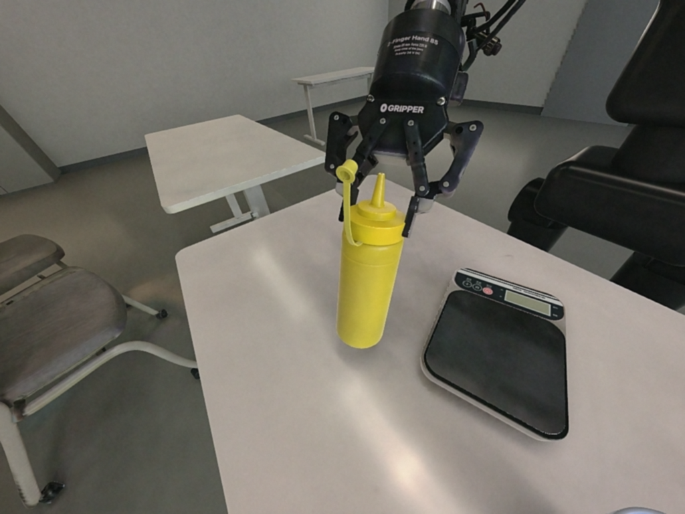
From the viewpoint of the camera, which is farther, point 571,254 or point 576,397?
point 571,254

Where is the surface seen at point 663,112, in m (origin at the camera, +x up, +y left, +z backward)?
(0.214, -0.477, -0.349)

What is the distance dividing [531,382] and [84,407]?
161.4cm

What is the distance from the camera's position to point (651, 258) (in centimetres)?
47.2

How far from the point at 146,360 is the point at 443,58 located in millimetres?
1576

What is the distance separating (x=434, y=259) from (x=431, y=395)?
0.806ft

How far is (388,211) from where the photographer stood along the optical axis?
8.40 inches

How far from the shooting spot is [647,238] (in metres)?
0.414

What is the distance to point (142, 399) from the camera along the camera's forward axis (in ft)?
3.365

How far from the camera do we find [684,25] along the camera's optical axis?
1.007ft

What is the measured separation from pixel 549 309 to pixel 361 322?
0.882 feet

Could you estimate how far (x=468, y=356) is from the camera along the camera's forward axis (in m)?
0.279

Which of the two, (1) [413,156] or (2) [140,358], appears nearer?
(1) [413,156]

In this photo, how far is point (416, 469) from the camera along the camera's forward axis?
0.785 feet

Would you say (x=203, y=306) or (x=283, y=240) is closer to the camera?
(x=203, y=306)

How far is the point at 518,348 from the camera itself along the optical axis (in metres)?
0.281

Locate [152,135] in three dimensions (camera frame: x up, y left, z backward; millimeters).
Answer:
(741, 1161, -1435)

